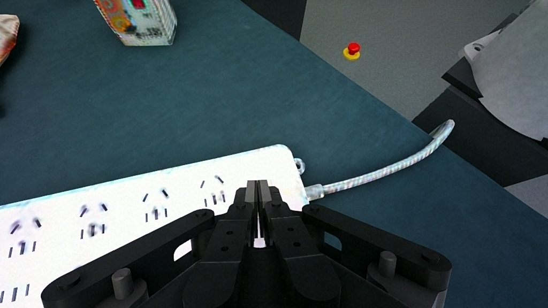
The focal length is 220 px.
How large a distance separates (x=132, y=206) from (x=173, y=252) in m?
0.104

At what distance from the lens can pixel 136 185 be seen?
6.86 inches

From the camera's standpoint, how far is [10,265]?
0.146m

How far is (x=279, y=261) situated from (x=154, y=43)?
301mm

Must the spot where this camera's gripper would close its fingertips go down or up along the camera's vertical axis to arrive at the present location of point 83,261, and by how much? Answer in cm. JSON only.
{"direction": "down", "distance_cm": 4.3}

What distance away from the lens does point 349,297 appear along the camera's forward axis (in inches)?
2.42

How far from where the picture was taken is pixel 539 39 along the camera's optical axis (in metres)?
0.219

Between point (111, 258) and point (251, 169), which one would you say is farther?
point (251, 169)

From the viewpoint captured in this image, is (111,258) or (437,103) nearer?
(111,258)

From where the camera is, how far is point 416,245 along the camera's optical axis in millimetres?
81

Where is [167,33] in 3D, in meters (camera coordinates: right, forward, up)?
(-0.126, 0.265, 0.143)

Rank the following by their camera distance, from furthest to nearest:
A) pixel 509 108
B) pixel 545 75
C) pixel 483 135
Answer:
pixel 483 135, pixel 509 108, pixel 545 75

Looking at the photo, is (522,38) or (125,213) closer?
(125,213)

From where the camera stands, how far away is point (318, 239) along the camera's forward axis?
0.106m

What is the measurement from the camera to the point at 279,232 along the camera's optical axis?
0.266ft

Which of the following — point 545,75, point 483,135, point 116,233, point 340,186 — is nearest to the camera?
point 116,233

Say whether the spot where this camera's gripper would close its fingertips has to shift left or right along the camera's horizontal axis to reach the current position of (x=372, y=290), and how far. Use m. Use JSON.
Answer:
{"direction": "right", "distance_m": 0.039}

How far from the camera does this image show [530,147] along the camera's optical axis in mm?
249

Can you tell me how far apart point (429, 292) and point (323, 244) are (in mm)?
46

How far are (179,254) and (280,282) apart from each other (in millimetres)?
115

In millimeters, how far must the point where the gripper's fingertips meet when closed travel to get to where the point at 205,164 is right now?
60

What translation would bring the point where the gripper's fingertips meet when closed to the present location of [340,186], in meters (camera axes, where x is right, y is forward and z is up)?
(0.069, 0.044, 0.001)

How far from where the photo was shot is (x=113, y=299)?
0.225 feet

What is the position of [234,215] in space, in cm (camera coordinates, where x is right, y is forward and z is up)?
(-1.8, 10.3, -2.8)

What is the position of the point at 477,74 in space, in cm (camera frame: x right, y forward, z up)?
(24.8, 27.3, 9.7)

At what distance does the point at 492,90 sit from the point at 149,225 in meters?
0.373

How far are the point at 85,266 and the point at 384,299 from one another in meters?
0.091
